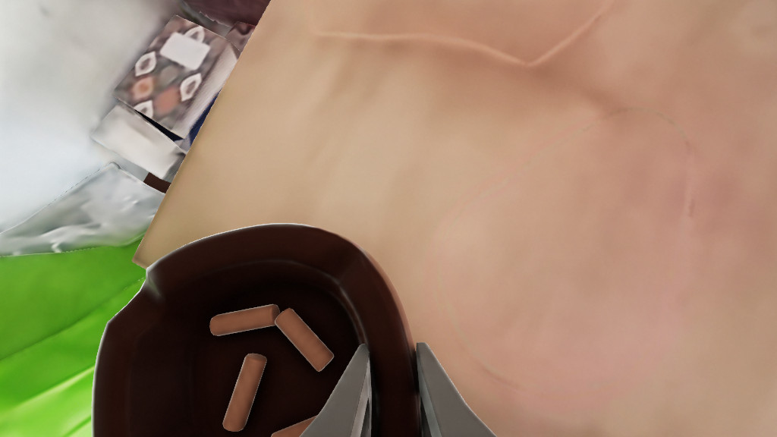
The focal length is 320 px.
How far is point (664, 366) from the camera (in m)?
0.157
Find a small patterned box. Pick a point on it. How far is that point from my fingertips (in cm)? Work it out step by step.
Where the fingertips would meet: at (393, 357), depth ≈ 10.5 cm
Small patterned box: at (202, 58), depth ≈ 45.2 cm
Forward = object depth − fingertip depth = 45.2 − 10.5 = 34.7 cm
Right of the fingertips ≈ -26.0 cm
Down from the fingertips ≈ -26.8 cm
Total distance = √(forward² + right² + down²) = √(34.7² + (-26.0)² + (-26.8)²) = 51.0 cm
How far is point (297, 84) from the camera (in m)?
0.209
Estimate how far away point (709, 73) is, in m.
0.179
